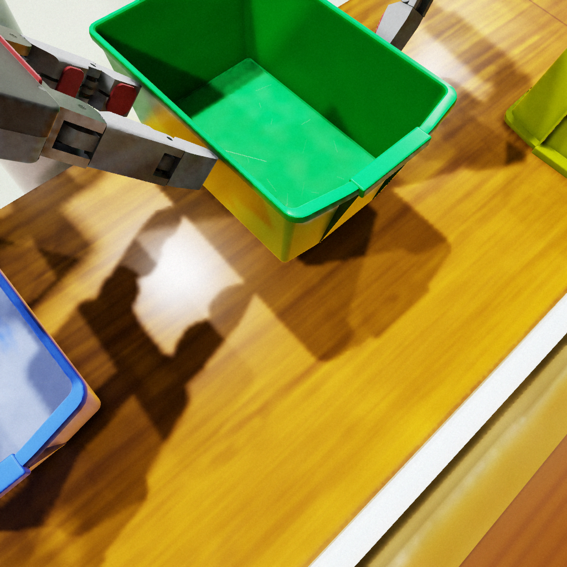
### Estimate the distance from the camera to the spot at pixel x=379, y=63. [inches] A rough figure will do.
The camera depth at the spot at pixel x=379, y=63 is 20 inches.

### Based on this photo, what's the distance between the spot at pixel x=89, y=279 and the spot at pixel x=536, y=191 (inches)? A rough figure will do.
Between the spot at pixel x=89, y=279 and the spot at pixel x=536, y=191, the distance is 23 inches.

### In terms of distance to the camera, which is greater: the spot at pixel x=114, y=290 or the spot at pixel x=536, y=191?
Ranking the spot at pixel x=114, y=290 and the spot at pixel x=536, y=191 by depth, the farther comes out as the spot at pixel x=536, y=191.

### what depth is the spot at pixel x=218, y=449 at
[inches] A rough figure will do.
The spot at pixel x=218, y=449 sits 19 inches from the camera.

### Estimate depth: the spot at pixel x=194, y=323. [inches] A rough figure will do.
From the viewpoint of this photo, the spot at pixel x=194, y=323 is 21 inches away.

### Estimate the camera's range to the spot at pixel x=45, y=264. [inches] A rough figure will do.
Along the camera's viewing axis, the spot at pixel x=45, y=264 is 21 inches out.

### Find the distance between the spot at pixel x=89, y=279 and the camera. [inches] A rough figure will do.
Looking through the camera, the spot at pixel x=89, y=279 is about 21 inches away.

